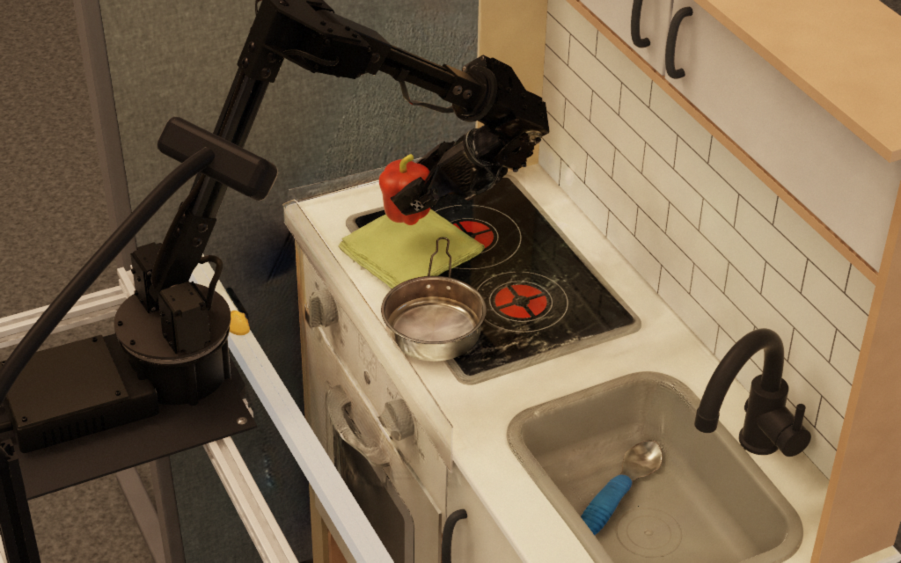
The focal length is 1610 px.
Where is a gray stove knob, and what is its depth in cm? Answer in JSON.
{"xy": [392, 419], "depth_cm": 150.3}
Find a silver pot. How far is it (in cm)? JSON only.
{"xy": [433, 303], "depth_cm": 154.9}
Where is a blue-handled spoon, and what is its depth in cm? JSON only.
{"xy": [640, 456], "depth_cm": 149.1}
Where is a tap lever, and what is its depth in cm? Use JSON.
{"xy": [791, 446], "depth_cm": 136.1}
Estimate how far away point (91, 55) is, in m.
1.649
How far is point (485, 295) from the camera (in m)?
1.563
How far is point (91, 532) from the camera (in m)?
2.223
